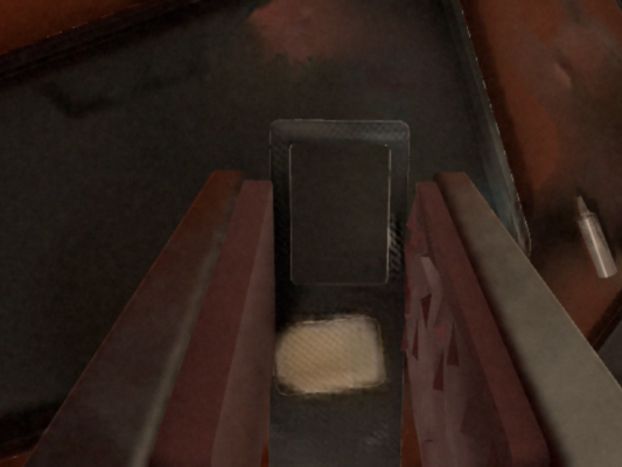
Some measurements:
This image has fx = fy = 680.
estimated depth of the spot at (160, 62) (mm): 147
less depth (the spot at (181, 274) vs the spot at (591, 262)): spot at (181, 274)
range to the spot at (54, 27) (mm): 149
